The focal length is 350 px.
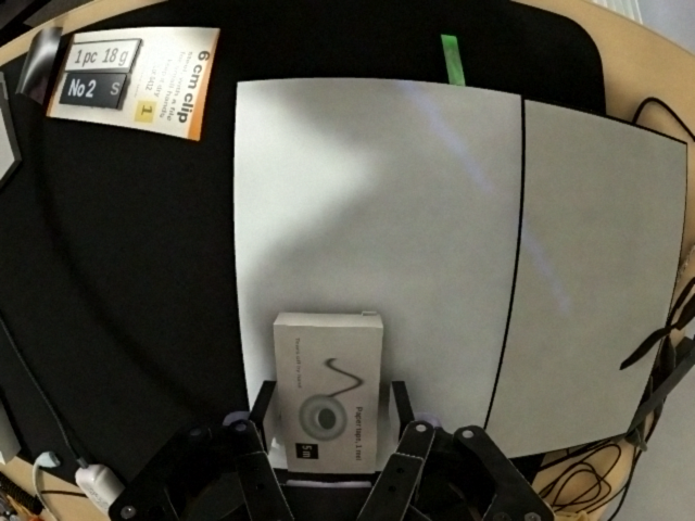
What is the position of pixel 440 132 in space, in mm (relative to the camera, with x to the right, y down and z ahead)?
(42, -58, 146)

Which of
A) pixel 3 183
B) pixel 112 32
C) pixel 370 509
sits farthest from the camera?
pixel 3 183

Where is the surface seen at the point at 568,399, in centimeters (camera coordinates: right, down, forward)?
(14.0, 8.8, 17.5)

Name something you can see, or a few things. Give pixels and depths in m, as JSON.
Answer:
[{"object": "white cable", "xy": [50, 460], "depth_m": 0.210}, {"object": "small white box", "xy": [337, 363], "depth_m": 0.152}, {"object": "flat packaging", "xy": [148, 76], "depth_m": 0.151}]

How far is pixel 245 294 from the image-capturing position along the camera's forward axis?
162 mm

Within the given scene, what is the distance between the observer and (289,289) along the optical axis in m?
0.161

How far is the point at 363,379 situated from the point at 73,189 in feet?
0.676

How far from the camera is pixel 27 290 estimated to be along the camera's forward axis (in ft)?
0.593

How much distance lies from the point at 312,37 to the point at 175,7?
0.288 feet

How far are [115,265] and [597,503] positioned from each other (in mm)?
483

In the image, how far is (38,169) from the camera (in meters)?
0.163

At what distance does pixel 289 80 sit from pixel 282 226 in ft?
0.222

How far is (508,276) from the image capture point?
0.528 feet

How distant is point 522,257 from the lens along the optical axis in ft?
0.517

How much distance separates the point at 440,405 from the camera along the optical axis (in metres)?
0.176

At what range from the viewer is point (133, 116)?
156mm

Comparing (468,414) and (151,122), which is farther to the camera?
(468,414)

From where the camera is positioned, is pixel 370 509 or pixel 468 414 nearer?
pixel 370 509
